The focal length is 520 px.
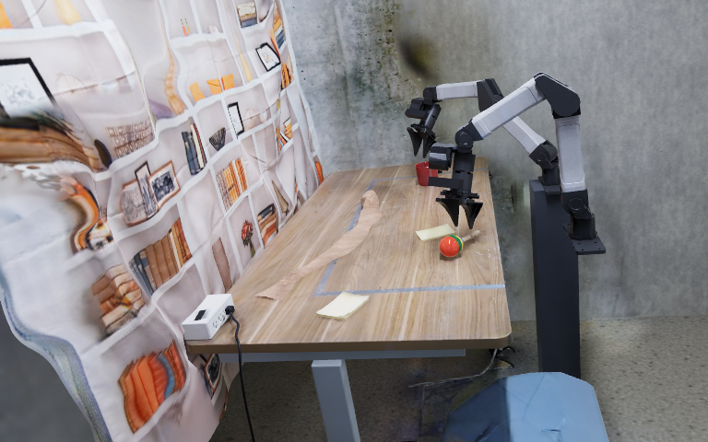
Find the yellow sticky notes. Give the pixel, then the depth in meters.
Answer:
[342, 307], 1.229 meters

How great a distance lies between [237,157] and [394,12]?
3.677ft

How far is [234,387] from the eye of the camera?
2.487m

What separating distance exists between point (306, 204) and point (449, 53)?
35.98 inches

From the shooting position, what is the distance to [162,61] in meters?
1.202

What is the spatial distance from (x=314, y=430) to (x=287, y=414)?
0.175 meters

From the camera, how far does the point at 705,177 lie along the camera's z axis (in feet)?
7.315

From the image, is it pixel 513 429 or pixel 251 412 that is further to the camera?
pixel 251 412

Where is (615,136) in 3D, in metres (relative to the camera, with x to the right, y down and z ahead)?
(1.126, -0.364, 2.246)

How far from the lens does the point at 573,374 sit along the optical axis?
6.698 feet

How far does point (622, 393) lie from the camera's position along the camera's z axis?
2039 mm

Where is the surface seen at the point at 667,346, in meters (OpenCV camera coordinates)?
(1.361, 0.546, 2.260)

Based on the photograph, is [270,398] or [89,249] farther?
[270,398]

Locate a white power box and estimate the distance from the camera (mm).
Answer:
(214, 308), 1241 mm

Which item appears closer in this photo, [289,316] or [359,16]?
[289,316]

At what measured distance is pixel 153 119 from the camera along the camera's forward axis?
1166 mm

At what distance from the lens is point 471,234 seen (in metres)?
1.484

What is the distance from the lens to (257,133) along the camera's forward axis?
174.4 cm

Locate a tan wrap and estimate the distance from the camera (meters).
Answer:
(368,211), 1.860 meters

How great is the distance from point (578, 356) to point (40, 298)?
185.3 cm
